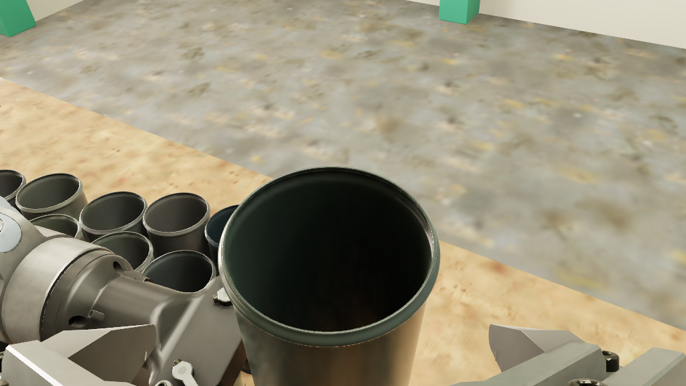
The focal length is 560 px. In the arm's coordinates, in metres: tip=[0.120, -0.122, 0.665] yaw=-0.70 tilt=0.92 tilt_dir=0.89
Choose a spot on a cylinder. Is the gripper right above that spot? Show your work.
Cylinder: pixel (321, 267)
Going straight down, the gripper lands: below the picture
Offset right in the picture ≈ -0.005 m
Offset up in the picture ≈ 0.096 m
Picture right, in the arm's axes = (cos(yaw), sin(yaw)) = (cos(-0.70), sin(-0.70)) = (0.765, -0.644)
Picture up, in the arm's axes = (-sin(yaw), cos(yaw)) = (0.644, 0.765)
Move = offset right · picture right + offset up · picture up = -0.005 · (0.765, -0.644) + 0.096 · (0.644, 0.765) = (0.058, 0.077) m
Target = tip + move = (0.120, -0.122) + (0.058, 0.077) = (0.178, -0.045) m
Length of the move = √(0.058² + 0.077²) = 0.096 m
Lined up (within 0.02 m)? 0.096 ≥ 0.02, so no
